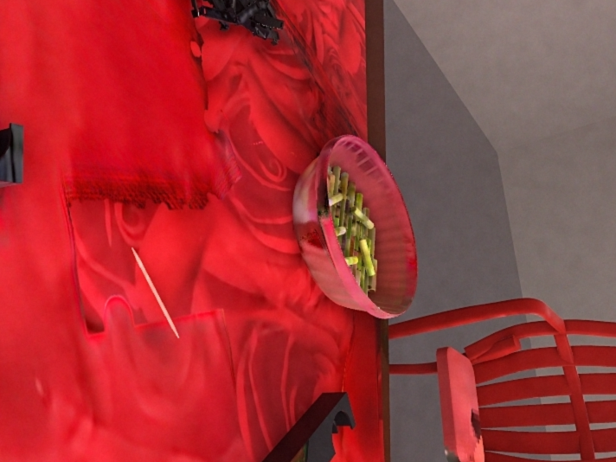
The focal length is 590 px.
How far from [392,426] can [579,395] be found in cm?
52.8

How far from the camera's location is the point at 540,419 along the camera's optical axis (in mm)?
1484

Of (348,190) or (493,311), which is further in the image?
(493,311)

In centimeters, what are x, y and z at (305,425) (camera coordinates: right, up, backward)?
(-0.2, -14.5, -45.2)

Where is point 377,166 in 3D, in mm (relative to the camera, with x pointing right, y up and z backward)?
(72, 67, -620)

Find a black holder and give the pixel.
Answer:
(307,442)

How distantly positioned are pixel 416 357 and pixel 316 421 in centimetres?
164.1

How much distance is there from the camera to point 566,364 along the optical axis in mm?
1492

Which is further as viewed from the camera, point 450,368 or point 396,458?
point 396,458

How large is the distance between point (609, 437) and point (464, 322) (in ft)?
1.339

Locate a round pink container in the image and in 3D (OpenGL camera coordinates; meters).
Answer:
[398,238], at (0.096, -0.007, -0.636)

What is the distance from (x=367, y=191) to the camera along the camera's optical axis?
0.635 m

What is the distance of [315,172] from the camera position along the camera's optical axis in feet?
1.705

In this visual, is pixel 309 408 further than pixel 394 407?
No

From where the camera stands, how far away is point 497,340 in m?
1.557

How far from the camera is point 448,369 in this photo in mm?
1415

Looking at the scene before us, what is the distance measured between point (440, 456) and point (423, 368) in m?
0.467

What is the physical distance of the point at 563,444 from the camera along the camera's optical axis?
1.436 meters

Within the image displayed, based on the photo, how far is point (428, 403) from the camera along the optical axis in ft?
6.620
